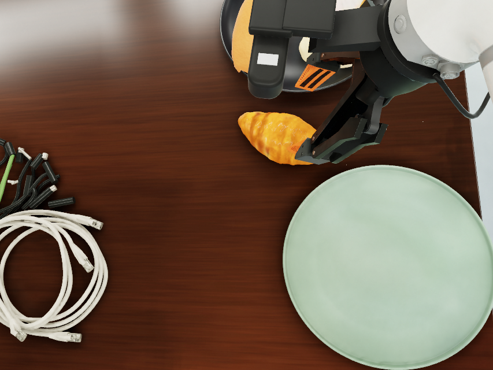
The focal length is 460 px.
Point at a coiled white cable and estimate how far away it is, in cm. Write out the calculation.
Position in the image: (10, 315)
Opposite edges: (39, 335), (41, 209)
Size in the image = √((41 − 39)² + (335 − 209)²) = 126 px
Real size ≈ 18.7 cm
Depth = focal length × real size / size in the image = 460 × 18.7 / 126 = 68.3 cm
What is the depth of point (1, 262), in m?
0.71
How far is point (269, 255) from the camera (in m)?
0.65
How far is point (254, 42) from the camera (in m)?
0.40
